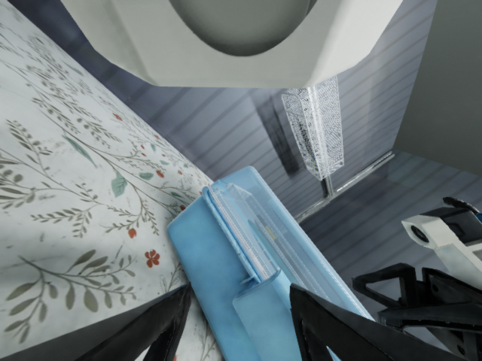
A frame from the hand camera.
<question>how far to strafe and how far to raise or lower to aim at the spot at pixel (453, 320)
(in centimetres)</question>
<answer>18 centimetres right / 5 centimetres down</answer>
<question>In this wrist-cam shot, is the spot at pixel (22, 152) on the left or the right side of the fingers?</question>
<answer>left</answer>
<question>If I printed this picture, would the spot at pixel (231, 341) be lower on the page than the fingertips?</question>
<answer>yes</answer>
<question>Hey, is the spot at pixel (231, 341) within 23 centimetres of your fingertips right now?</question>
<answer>yes</answer>
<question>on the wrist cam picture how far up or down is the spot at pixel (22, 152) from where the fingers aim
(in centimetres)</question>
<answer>9 centimetres up</answer>
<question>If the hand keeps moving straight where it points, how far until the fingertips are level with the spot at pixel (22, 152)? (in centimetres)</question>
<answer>3 centimetres</answer>
